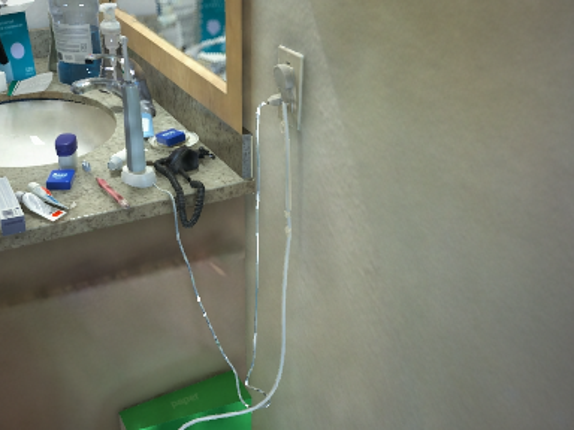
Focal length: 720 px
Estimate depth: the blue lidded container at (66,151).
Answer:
Around 123.9 cm.
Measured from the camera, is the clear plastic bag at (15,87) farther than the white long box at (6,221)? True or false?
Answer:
True.
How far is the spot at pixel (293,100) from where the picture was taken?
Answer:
Around 105.0 cm.
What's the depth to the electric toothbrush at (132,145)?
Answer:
Around 119.4 cm.
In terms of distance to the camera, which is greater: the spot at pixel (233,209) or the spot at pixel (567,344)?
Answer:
The spot at pixel (233,209).
